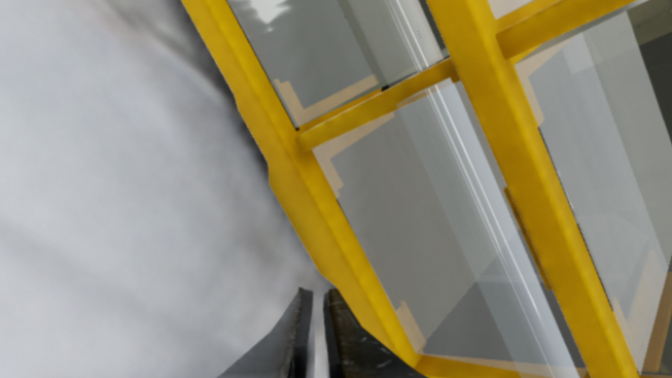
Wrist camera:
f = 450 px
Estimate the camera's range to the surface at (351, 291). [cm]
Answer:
roughly 20.6 cm
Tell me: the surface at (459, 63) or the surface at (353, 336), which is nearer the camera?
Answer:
the surface at (353, 336)
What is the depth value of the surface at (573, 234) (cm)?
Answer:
roughly 13.0 cm
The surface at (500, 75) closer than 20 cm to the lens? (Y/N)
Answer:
Y
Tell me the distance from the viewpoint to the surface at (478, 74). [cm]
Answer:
roughly 12.3 cm
